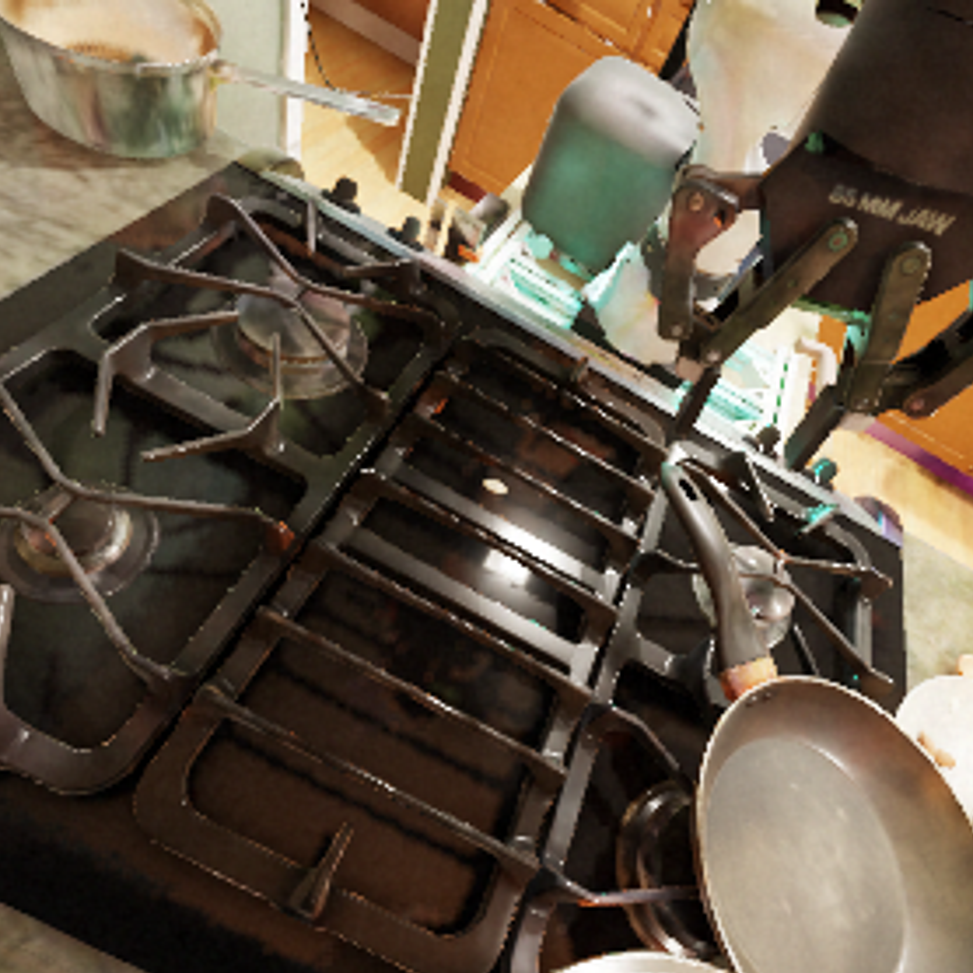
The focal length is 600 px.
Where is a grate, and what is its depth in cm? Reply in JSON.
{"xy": [512, 873], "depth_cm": 32.6}
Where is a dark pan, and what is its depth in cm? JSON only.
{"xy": [806, 883], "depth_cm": 35.2}
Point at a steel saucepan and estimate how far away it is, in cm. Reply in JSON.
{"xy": [117, 92], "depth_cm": 49.8}
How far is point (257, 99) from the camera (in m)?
1.064
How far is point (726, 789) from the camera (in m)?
0.365
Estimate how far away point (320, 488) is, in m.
0.416
